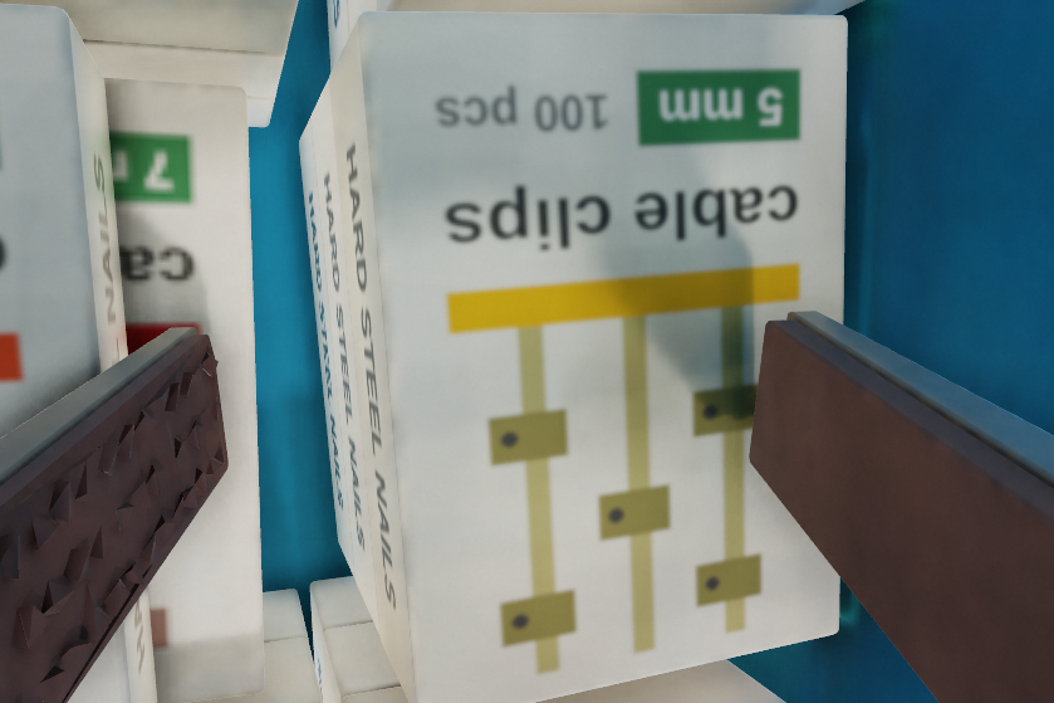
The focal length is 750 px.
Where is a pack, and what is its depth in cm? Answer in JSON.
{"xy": [560, 389], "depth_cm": 9.8}
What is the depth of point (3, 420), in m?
0.083
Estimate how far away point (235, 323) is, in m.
0.112
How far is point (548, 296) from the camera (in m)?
0.096
